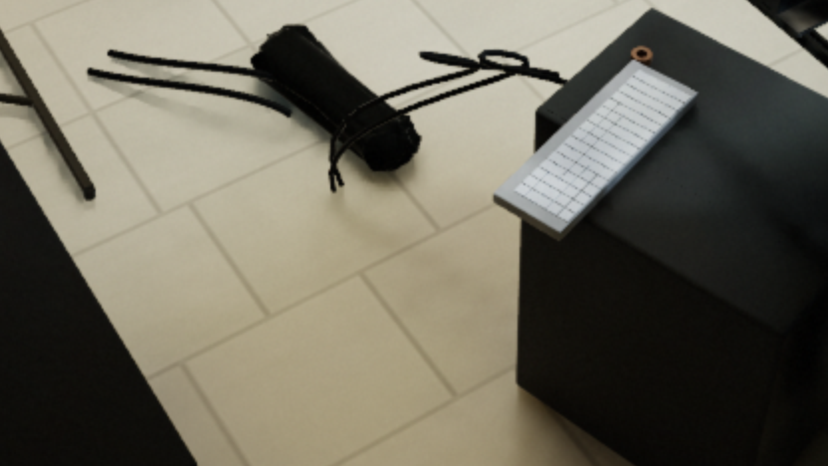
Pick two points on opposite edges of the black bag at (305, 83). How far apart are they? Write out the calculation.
Real size ≈ 12.1 cm
Edge pixels: (289, 101), (332, 55)
Size in the image = √((332 − 289)² + (101 − 55)²) = 63 px
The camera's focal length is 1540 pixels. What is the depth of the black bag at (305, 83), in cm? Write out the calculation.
Distance = focal length × real size ÷ size in the image = 1540 × 12.1 ÷ 63 = 295.8 cm
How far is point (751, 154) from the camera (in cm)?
218.4
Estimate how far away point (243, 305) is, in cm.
263.9
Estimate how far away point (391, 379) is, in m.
2.528
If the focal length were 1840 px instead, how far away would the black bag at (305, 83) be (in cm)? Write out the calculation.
Distance = focal length × real size ÷ size in the image = 1840 × 12.1 ÷ 63 = 353.4 cm
